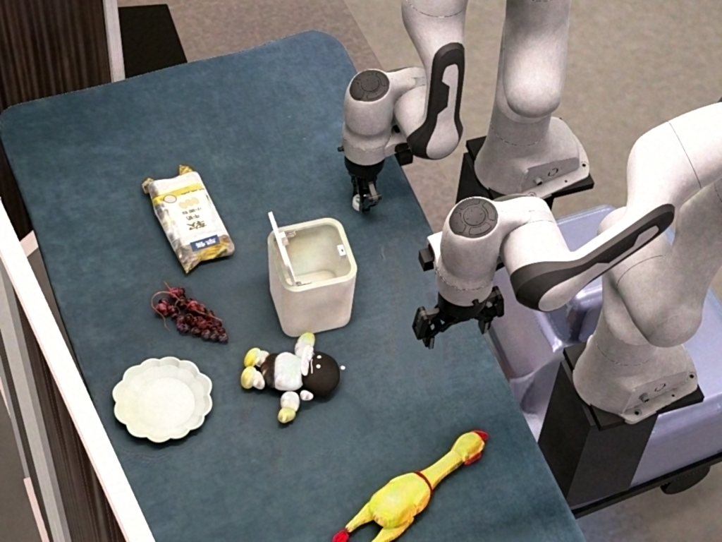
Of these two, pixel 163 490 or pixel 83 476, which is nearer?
pixel 83 476

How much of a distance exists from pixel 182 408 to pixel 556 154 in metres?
0.86

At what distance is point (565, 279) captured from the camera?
238.7 cm

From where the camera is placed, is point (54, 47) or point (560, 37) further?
point (54, 47)

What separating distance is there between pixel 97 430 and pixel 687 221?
120.5 centimetres

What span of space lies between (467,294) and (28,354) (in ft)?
2.25

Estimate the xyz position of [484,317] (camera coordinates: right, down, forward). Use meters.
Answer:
(0.196, 0.074, 2.619)

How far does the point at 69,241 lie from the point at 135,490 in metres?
0.54

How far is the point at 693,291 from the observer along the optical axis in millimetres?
2619

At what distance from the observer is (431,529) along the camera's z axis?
2.81 meters

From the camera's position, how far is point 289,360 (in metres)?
2.93

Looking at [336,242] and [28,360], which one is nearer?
[28,360]

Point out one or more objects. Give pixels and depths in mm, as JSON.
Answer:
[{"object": "dark red grapes", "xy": [162, 307], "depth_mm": 2996}, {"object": "yellow rubber chicken", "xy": [416, 490], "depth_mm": 2787}, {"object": "white bin", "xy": [295, 254], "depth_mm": 3022}, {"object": "white flower-shaped plate", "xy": [139, 397], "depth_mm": 2919}]

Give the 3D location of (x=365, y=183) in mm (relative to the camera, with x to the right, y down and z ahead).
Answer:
(8, -162, 3067)

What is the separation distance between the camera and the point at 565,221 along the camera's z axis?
3.17 meters

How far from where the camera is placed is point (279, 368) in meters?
2.91

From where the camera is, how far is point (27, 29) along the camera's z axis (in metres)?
3.41

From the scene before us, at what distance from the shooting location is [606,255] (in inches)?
94.10
